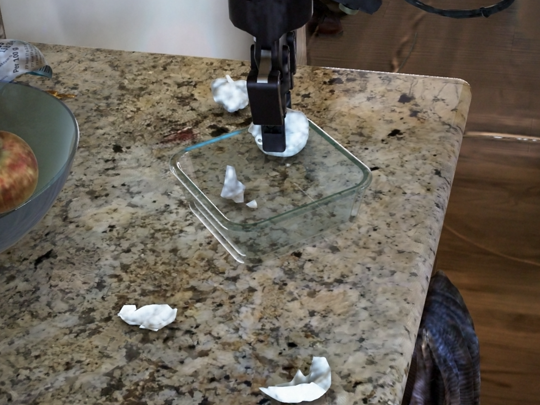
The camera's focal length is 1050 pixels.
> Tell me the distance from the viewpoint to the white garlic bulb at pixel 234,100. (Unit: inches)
48.3in, roughly.
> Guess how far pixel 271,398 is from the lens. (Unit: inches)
Its depth is about 34.0in.
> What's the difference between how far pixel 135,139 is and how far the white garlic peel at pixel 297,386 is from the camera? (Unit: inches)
Close to 15.0in.
